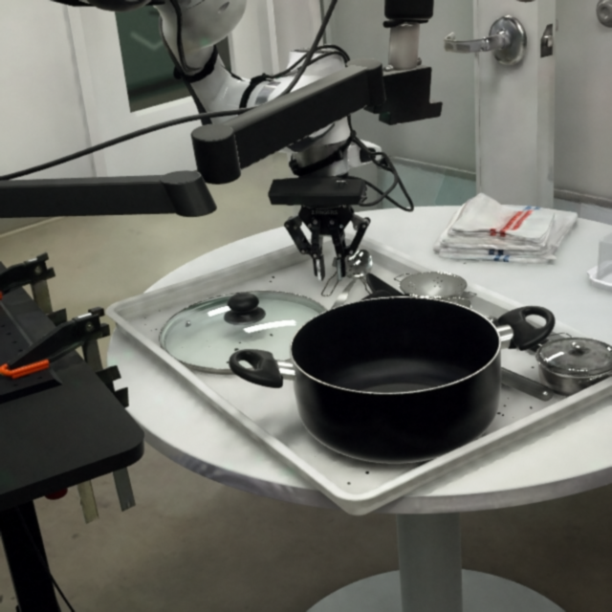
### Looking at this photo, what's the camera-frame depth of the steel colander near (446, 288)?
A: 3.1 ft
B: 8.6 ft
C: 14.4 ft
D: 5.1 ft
D: 5.1 ft

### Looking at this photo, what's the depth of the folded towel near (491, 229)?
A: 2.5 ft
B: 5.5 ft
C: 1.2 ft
B: 5.5 ft

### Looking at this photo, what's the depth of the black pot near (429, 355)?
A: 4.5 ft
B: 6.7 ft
A: 4.5 ft

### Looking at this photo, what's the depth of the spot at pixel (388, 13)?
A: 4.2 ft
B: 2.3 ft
B: 2.3 ft

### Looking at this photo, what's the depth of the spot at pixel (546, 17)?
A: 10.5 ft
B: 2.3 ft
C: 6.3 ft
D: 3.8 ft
C: 6.3 ft

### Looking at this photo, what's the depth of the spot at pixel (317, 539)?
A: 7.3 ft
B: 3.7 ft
A: 7.3 ft

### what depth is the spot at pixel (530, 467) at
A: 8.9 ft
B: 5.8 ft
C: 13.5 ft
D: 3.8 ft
D: 3.8 ft

